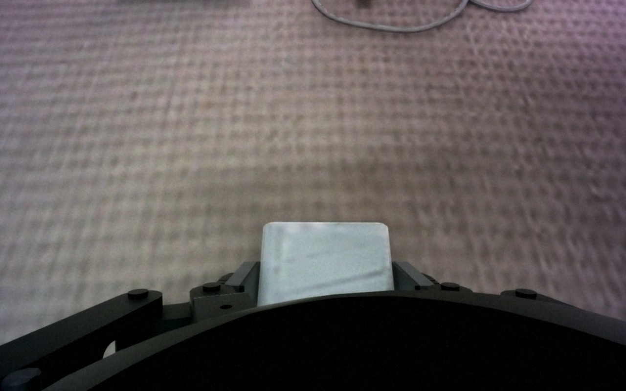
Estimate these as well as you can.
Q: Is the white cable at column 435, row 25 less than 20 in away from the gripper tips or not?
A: yes
